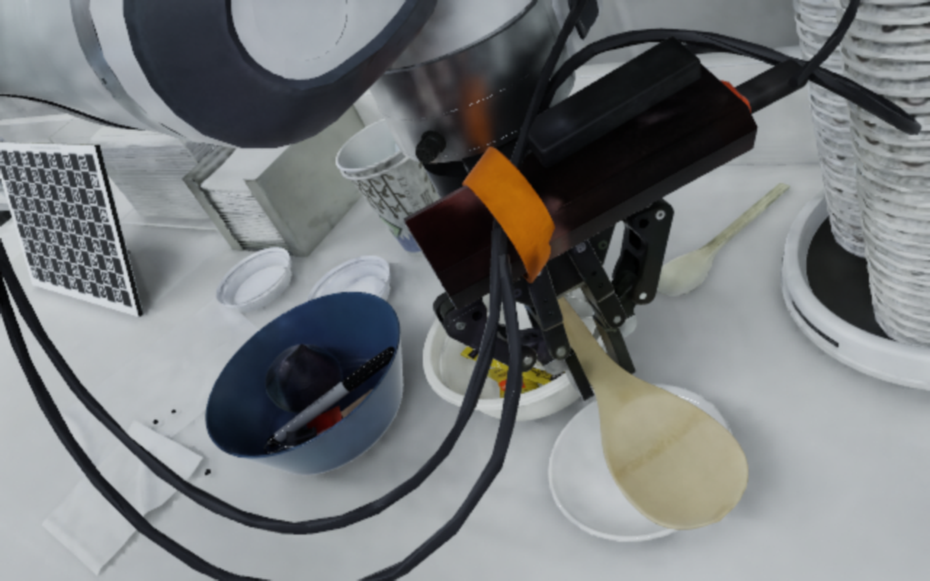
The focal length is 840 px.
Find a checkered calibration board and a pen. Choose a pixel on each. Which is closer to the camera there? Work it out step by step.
Checkered calibration board: pixel (83, 227), depth ≈ 101.3 cm
Pen: pixel (295, 423), depth ≈ 69.2 cm
Compare the depths: 69.2 < 101.3
Closer: pen
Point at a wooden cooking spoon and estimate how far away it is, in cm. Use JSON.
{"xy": [702, 482], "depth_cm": 39.3}
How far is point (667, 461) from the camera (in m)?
0.413
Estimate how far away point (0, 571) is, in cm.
74.6
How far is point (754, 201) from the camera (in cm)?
70.6
